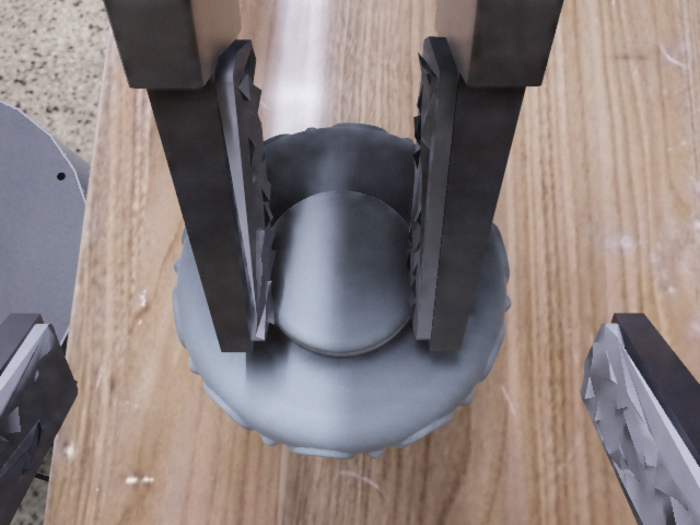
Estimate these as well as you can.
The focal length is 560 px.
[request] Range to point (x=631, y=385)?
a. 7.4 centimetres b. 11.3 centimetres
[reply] a
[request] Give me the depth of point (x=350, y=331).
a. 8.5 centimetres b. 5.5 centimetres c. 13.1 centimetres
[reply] a
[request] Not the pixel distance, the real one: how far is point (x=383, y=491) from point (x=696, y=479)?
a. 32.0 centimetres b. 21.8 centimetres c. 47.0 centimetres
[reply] b
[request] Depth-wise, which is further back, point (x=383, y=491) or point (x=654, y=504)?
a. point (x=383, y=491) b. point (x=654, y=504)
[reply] a
